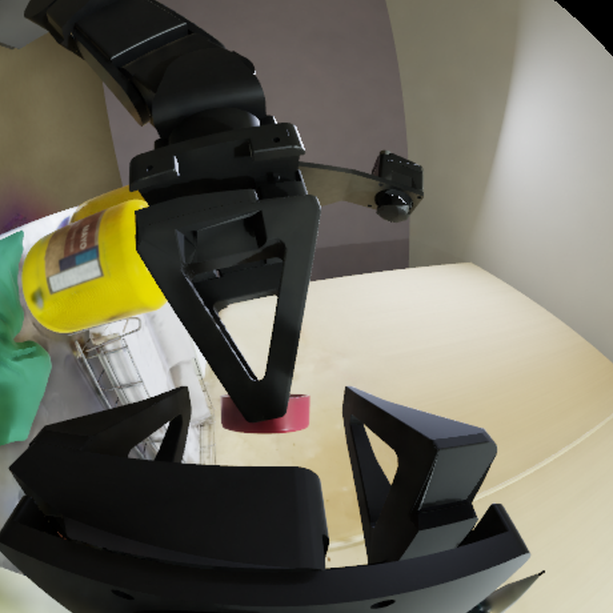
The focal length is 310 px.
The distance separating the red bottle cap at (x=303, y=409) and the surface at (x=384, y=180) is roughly 115 mm.
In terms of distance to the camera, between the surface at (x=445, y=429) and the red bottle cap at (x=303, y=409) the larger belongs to the red bottle cap at (x=303, y=409).
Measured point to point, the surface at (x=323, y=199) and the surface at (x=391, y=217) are 37 mm apart.
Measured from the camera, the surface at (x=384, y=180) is 144 mm away.
